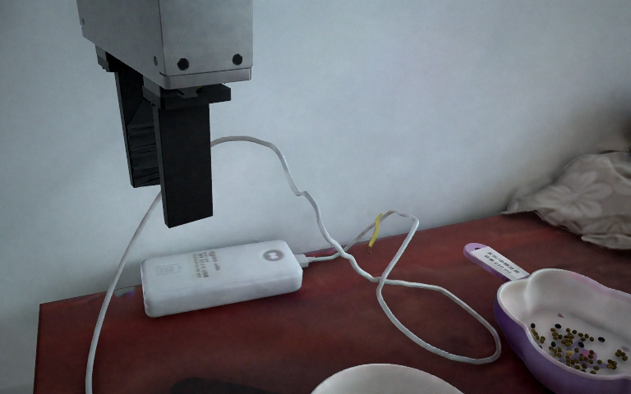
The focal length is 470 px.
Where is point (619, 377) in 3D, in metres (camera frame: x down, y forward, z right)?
(0.133, 0.349, 0.224)

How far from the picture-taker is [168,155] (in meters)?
0.259

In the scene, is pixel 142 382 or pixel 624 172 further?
pixel 624 172

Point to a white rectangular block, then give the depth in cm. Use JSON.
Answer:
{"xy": [206, 286], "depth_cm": 43.4}

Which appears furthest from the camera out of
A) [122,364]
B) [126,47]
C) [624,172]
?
[624,172]

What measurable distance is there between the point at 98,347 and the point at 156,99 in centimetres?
25.8

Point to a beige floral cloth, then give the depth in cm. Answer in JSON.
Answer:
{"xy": [601, 217], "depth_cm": 60.7}

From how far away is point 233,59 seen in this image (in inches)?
8.69

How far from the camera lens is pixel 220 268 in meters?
0.459

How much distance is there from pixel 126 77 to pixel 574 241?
0.568m

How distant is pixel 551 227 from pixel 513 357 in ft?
0.938

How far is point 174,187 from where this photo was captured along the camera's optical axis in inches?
10.64

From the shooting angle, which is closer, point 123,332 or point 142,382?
point 142,382

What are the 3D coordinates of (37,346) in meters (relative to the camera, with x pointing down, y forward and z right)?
(0.123, 0.390, -0.229)

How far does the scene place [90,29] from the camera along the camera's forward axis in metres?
0.284

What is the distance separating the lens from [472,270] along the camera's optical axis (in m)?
0.535

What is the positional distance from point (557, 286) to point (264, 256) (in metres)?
0.298

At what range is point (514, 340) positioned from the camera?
40.5 centimetres

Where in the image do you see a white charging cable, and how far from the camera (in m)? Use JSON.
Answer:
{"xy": [381, 280], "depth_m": 0.398}

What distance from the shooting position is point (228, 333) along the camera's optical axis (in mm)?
418
